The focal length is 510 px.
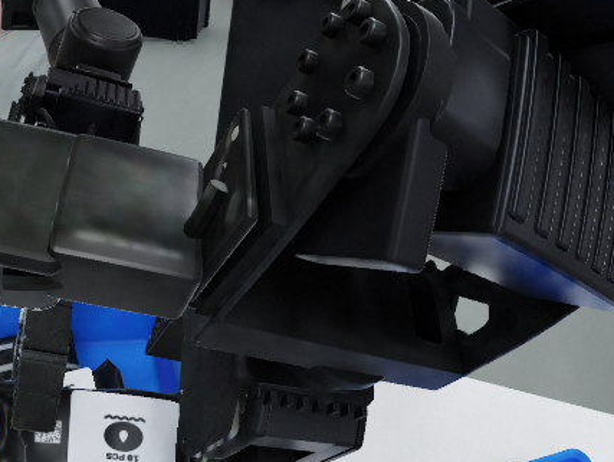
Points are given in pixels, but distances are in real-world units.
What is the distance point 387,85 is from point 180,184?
0.204 feet

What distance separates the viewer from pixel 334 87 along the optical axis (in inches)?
3.80

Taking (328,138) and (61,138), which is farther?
(61,138)

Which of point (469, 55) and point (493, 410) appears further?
point (493, 410)

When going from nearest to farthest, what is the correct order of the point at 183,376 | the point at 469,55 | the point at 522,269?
the point at 469,55
the point at 522,269
the point at 183,376

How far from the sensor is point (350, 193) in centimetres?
9.6

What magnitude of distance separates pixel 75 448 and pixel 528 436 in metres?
0.547

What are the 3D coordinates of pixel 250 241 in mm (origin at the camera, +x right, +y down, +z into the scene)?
(-11, 2, 104)

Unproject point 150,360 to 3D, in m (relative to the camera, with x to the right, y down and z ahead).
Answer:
(-0.171, 0.141, 0.531)

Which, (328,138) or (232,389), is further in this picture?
(232,389)

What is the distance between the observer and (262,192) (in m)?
0.105

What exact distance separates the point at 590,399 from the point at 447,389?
5.145 ft

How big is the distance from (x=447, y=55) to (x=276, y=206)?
0.043 metres

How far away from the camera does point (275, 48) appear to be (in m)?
0.707

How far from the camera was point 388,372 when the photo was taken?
0.156 meters

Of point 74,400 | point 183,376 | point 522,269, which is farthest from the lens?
point 74,400

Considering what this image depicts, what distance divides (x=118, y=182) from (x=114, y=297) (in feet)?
0.089

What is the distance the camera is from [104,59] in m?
0.408

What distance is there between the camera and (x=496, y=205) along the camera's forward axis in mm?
88

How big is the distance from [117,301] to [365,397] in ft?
0.307

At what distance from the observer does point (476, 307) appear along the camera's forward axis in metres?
2.017

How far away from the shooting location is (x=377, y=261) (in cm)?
8.5

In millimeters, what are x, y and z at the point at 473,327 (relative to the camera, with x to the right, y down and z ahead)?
(656, 352, 1914)
